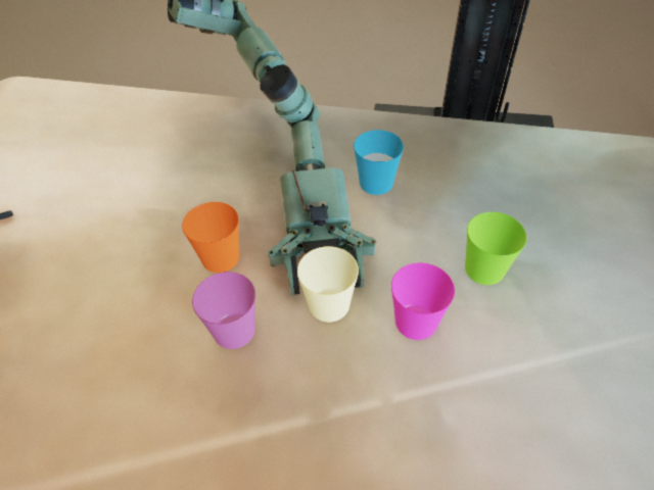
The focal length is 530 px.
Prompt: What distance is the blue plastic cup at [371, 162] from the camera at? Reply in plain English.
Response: Depth: 81.0 cm.

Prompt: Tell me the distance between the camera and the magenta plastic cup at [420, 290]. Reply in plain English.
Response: Close to 71.6 cm.

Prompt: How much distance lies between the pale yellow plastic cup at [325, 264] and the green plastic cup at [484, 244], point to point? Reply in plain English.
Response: It's about 24.0 cm.

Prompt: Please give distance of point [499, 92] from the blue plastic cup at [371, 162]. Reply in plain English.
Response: Somewhere around 72.3 cm.

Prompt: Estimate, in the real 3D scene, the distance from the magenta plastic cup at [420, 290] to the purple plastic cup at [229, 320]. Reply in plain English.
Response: Best guess: 26.4 cm.

